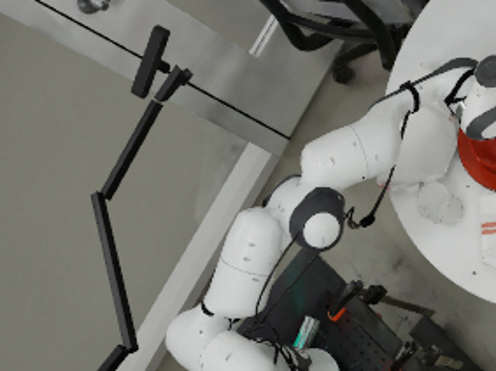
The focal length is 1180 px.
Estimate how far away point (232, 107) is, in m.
3.621
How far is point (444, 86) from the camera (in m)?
2.331
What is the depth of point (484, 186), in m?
2.536
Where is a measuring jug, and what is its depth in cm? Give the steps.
Pixel: (428, 207)
Opposite edges: (424, 185), (453, 225)
Apparent size = sqrt((453 - 424)^2 + (225 - 185)^2) = 49 px
True size: about 10.8 cm
Distance = focal length * true size / apparent size = 1180 * 10.8 / 49 = 260.1 cm
